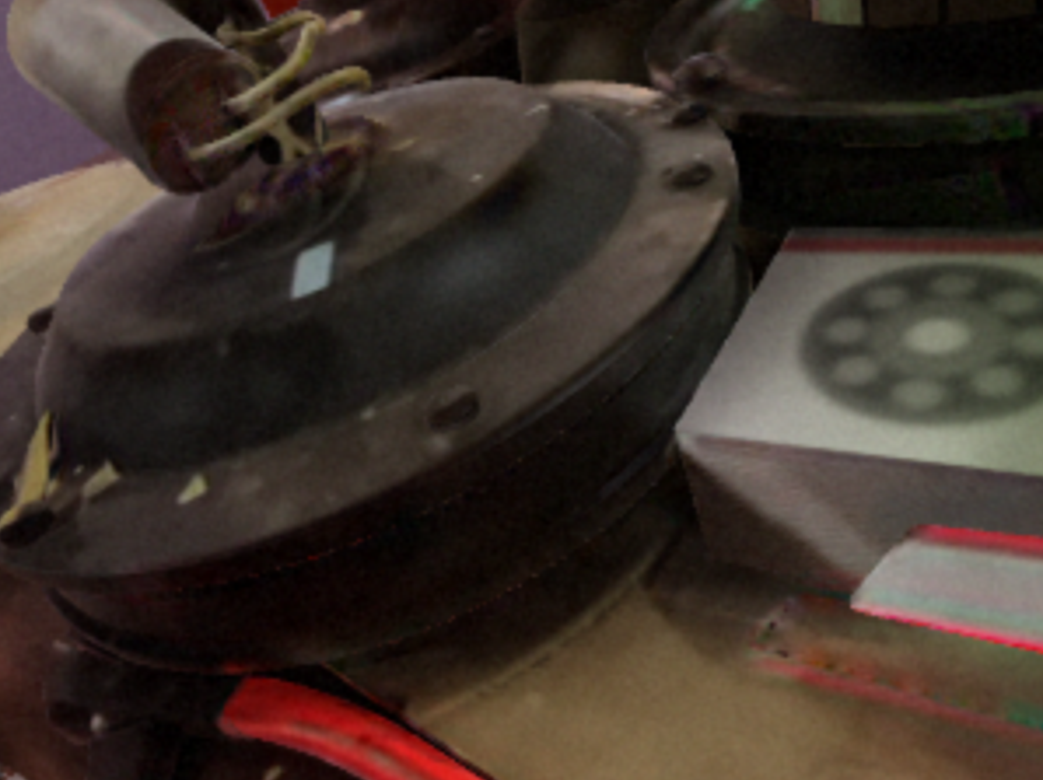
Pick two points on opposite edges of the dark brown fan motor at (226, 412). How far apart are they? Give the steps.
True size ~ 14.6 cm
Opposite edges: (101, 646), (401, 88)
Size in the image = sqrt((401 - 101)**2 + (646 - 88)**2) = 634 px
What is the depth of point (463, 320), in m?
0.139
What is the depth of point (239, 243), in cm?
16.0
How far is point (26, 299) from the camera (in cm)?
24.5
